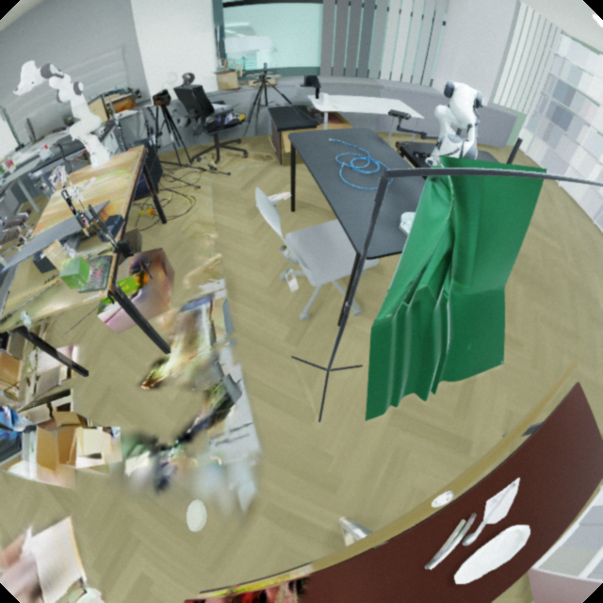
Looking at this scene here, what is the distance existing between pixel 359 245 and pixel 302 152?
88.8 cm

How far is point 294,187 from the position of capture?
7.250 ft

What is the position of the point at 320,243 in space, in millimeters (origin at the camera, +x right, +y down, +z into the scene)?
(114, -341, 1647)

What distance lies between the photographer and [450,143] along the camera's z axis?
3.029 ft

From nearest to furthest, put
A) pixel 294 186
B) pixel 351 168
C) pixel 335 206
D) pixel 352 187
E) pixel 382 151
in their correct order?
pixel 335 206 → pixel 352 187 → pixel 351 168 → pixel 382 151 → pixel 294 186

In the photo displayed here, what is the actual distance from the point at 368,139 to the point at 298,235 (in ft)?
3.12

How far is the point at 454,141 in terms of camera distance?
0.91 m

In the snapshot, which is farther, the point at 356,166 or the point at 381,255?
the point at 356,166

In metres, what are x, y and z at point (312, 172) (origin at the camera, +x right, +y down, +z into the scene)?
(0.063, -0.747, 1.536)

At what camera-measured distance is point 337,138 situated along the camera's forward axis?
1813 millimetres

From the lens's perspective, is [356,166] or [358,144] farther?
[358,144]

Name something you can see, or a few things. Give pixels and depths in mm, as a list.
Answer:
- light grey chair (323, 246): 1635 mm

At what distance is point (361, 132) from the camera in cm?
189.2

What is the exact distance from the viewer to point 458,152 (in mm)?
942

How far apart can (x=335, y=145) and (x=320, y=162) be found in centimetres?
28.1

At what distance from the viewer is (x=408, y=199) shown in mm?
1429

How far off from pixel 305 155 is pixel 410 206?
2.435 ft

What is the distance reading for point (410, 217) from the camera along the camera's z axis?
51.74 inches
